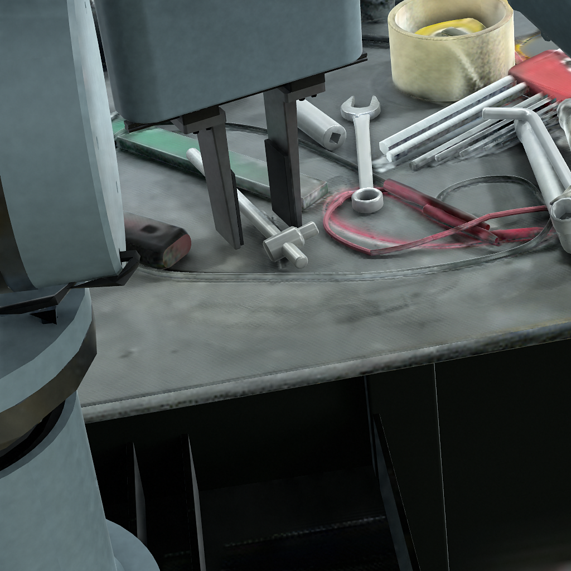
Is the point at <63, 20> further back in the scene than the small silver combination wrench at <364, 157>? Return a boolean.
false
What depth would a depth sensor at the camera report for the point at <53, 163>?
about 47.6cm
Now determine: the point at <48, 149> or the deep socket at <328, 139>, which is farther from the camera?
the deep socket at <328, 139>
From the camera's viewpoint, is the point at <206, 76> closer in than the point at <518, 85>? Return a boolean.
true
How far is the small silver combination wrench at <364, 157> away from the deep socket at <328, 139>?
about 3.4cm
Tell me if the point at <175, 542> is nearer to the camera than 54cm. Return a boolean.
false
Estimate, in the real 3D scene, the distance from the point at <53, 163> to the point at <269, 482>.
about 63.3cm
